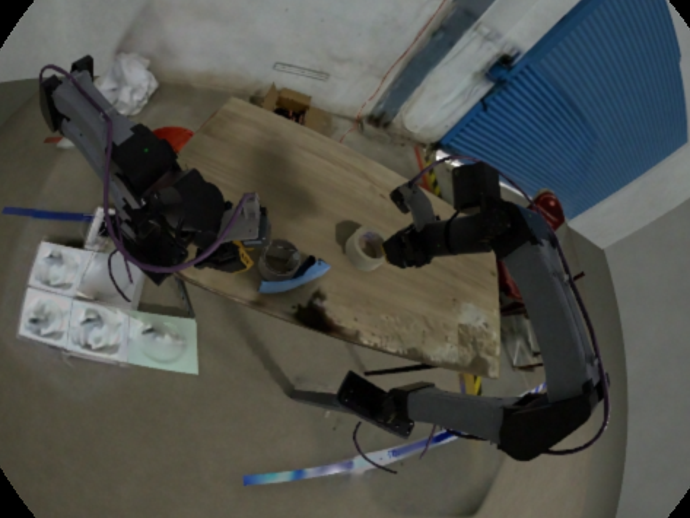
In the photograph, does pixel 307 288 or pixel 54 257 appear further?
pixel 54 257

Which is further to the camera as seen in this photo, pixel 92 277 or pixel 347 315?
pixel 92 277

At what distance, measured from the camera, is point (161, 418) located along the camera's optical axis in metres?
0.88

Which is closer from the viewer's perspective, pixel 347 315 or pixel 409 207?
pixel 409 207

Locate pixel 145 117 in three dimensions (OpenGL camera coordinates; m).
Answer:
(-1.319, 0.924, -1.362)

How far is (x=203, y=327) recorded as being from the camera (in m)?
1.12

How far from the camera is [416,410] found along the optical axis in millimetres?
411

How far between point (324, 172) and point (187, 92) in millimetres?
1666

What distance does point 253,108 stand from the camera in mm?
765

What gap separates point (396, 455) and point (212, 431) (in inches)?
36.62

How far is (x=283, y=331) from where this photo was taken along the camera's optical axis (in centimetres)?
127.8

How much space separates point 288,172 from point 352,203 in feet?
0.64

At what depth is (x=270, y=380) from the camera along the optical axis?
115.8cm

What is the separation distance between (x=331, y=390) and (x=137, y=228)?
1147mm

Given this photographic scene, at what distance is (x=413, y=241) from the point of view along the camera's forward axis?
16.59 inches

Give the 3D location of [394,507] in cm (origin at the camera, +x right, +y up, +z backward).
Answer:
(25.6, -133.1, -108.2)

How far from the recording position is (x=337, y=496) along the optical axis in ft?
3.34

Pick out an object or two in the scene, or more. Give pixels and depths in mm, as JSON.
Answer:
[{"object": "blue tape dispenser", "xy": [314, 270], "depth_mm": 576}, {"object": "pale green box", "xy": [177, 333], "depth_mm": 1000}, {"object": "off-white tape roll", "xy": [353, 248], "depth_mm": 660}]
